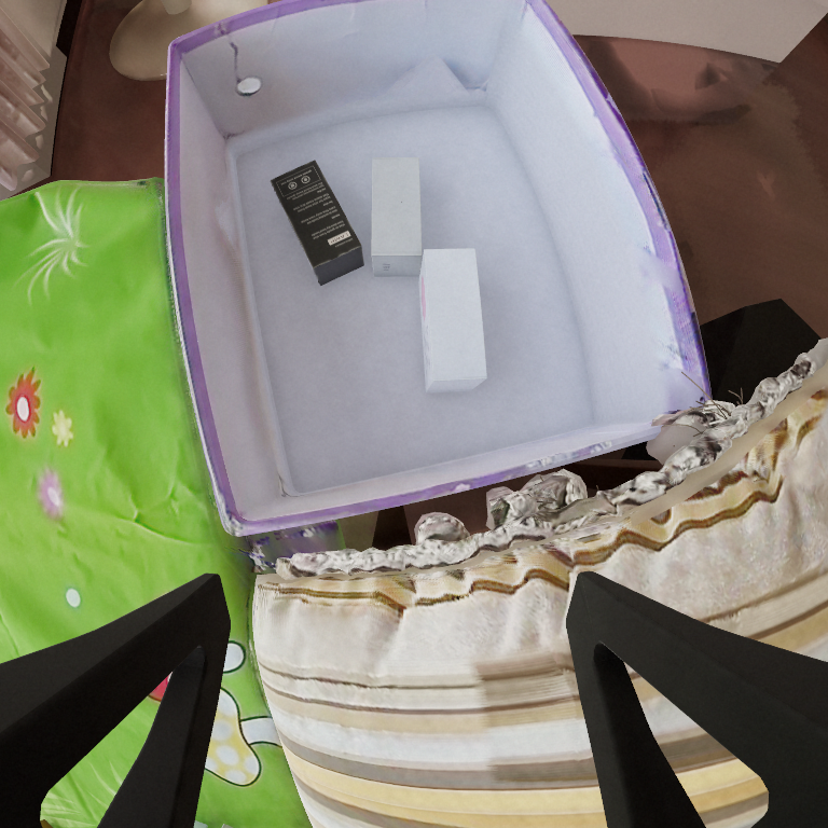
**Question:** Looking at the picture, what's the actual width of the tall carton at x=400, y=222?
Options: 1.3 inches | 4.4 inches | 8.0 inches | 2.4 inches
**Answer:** 1.3 inches

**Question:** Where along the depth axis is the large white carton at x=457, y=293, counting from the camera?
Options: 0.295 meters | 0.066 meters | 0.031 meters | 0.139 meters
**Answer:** 0.295 meters

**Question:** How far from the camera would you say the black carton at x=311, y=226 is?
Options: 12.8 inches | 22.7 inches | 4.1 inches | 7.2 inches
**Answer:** 12.8 inches

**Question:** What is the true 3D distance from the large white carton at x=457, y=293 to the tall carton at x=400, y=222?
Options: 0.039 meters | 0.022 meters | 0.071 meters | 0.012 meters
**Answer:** 0.071 meters

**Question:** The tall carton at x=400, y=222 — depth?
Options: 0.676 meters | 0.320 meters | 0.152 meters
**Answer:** 0.320 meters

